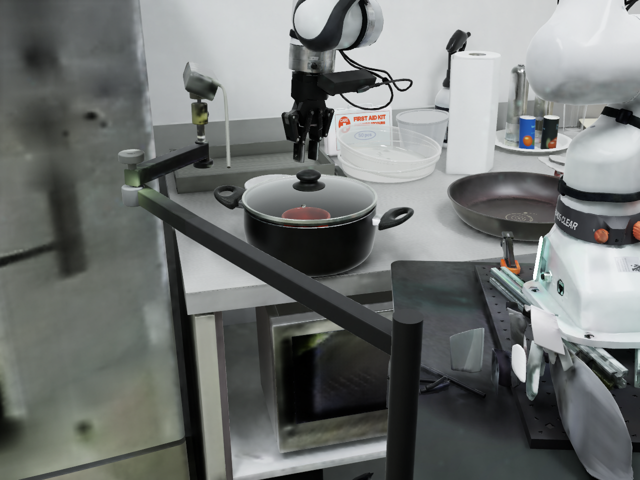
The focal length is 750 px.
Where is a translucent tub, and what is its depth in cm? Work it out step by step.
Position in the image: (410, 132)
Endpoints: (401, 137), (444, 135)
Size in the image = sqrt((444 - 401)**2 + (137 - 135)**2) = 43 px
Real size ~ 11.3 cm
Depth = focal length * real size / size in the image = 750 * 11.3 / 43 = 197.1 cm
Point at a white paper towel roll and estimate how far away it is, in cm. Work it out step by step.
Position in the image: (479, 109)
Endpoints: (470, 174), (476, 51)
Size in the image = sqrt((476 - 470)**2 + (174 - 51)**2) = 123 px
Real size ~ 30.1 cm
Depth = focal length * real size / size in the image = 750 * 30.1 / 123 = 183.5 cm
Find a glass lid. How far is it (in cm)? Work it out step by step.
Position in the image: (290, 206)
Endpoints: (242, 197), (377, 197)
Size in the image = 377 - 242 = 135 px
Real size ~ 24.5 cm
Depth = focal length * real size / size in the image = 750 * 24.5 / 135 = 136.1 cm
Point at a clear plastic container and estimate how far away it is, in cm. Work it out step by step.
Position in the image: (393, 162)
Endpoints: (340, 149), (439, 158)
Size in the image = sqrt((439 - 340)**2 + (158 - 149)**2) = 99 px
Real size ~ 24.4 cm
Depth = focal length * real size / size in the image = 750 * 24.4 / 99 = 184.8 cm
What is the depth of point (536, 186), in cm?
166.9
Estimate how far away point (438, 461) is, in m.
0.807
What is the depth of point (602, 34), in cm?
89.3
